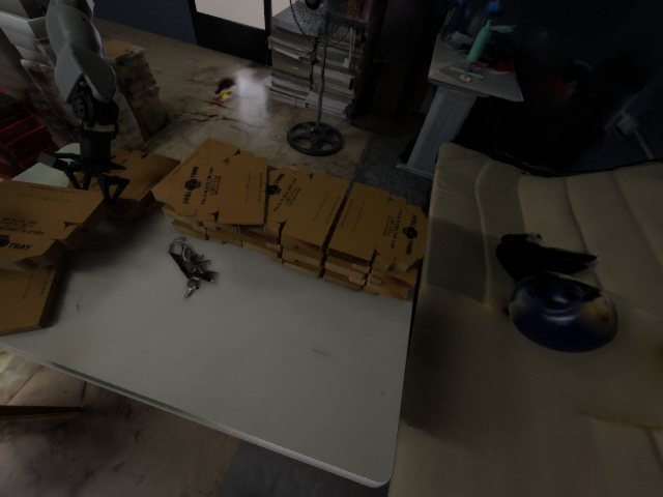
range delta the blue helmet near <580, 308> minus the brown cardboard blank near <197, 183>:
18.5 cm.
camera depth of the spot at <139, 473>:
103.0 cm.
the spot at <508, 484> distance to camera:
80.1 cm.
nearest pick (the spot at <145, 78>, the spot at <250, 312>):
The spot at <250, 312>.
line length the spot at <50, 111> to the brown cardboard blank near <197, 183>:
180.6 cm.
farthest of the spot at <378, 383> and the spot at <234, 444>:
The spot at <234, 444>.
the spot at <50, 111> distance from lens:
168.0 cm.
